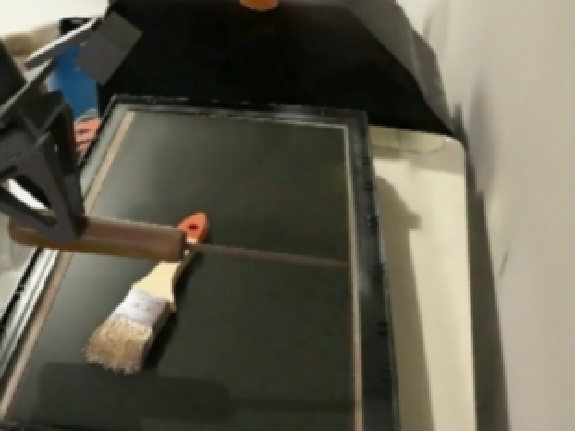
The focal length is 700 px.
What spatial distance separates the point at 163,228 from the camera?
0.446m

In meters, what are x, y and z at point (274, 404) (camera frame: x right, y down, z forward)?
(-0.006, 0.119, 0.434)

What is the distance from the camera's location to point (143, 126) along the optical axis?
700mm

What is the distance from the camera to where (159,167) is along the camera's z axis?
2.097 ft

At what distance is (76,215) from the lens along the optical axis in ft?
1.462

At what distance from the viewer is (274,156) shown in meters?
0.668

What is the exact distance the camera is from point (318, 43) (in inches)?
32.66

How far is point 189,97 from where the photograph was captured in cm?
88.4

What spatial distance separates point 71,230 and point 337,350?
0.196 metres

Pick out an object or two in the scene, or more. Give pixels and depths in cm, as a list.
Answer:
- screwdriver (98,235): 43.8 cm

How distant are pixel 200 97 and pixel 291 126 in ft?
0.682

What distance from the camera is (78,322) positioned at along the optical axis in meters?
0.475

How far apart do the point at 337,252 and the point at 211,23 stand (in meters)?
0.407

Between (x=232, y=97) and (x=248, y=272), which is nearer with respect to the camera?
(x=248, y=272)

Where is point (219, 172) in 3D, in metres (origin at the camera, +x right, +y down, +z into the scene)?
(-0.062, -0.039, 0.638)

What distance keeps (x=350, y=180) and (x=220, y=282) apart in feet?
0.591
